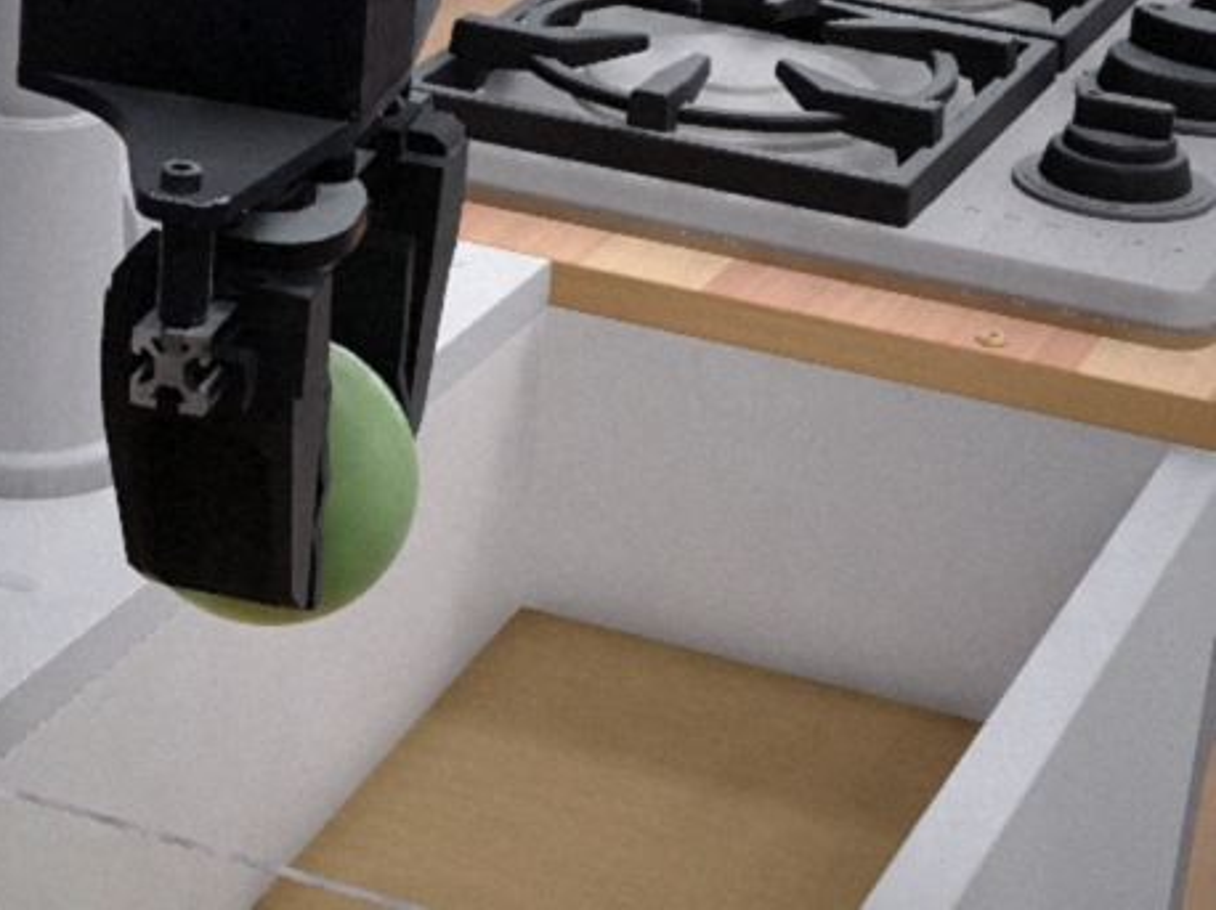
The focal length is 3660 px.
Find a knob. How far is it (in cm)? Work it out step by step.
Position in the image: (1132, 155)
Opposite edges: (1051, 136), (1188, 161)
Apparent size = √((1188 − 1051)² + (161 − 136)²) = 139 px
True size ≈ 3.3 cm
Depth = focal length × true size / apparent size = 3660 × 3.3 / 139 = 86.9 cm
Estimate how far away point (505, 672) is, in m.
0.854
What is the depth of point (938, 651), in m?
0.841
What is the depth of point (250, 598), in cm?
48.1
